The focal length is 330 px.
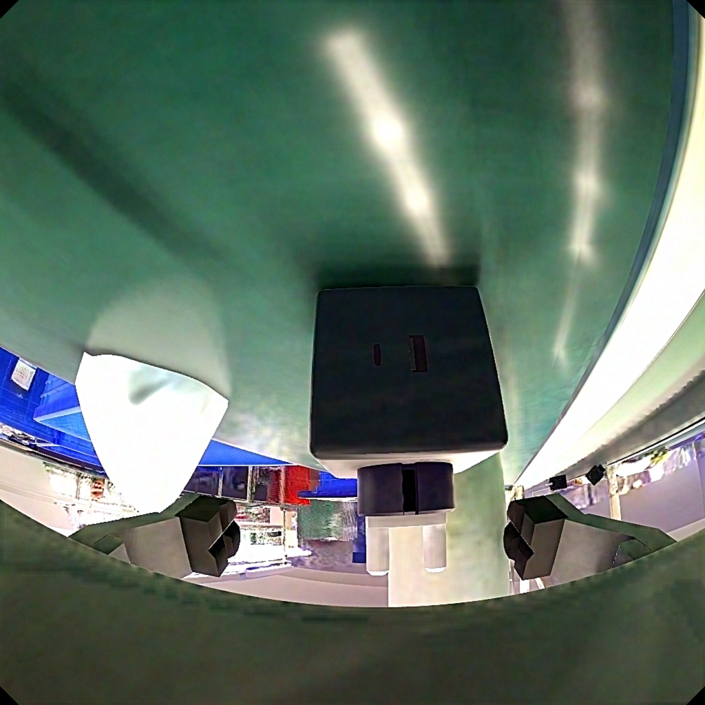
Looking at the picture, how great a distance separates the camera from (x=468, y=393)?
0.297 feet

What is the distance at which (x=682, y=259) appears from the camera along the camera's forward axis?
0.077 metres

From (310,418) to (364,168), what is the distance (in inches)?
2.66

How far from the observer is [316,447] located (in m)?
0.087

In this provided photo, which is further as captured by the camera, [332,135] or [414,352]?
[414,352]

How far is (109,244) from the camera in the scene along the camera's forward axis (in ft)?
0.284

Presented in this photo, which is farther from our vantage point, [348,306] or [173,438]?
[173,438]

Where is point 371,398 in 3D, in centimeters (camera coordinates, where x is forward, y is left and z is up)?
(9.2, -0.5, -1.3)

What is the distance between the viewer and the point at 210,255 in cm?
9.7

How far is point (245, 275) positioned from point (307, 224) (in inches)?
1.25

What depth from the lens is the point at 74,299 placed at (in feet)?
0.363

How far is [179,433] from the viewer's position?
0.174 metres

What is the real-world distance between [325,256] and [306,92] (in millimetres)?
52

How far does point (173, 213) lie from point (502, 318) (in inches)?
4.99

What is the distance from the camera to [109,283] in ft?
0.343

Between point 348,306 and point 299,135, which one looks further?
point 348,306

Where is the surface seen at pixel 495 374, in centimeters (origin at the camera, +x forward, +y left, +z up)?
(9.3, -4.2, -0.6)
